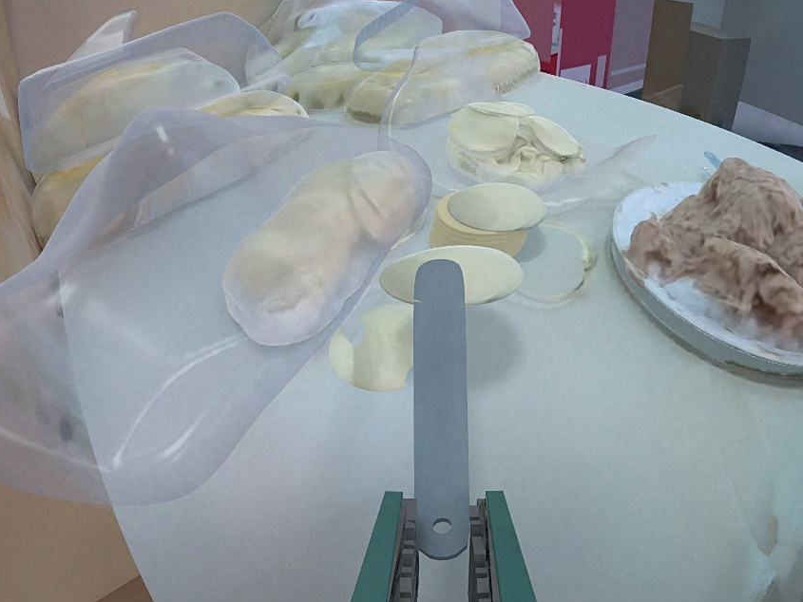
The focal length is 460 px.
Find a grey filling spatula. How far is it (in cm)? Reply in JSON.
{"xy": [431, 377], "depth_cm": 15.3}
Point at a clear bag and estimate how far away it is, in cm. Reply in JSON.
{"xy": [140, 296], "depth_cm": 18.8}
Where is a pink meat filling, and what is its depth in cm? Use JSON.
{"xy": [727, 245], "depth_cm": 25.6}
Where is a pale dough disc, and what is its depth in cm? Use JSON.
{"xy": [480, 269], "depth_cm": 23.0}
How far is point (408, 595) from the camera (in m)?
0.067
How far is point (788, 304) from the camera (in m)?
0.217
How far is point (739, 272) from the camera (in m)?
0.240
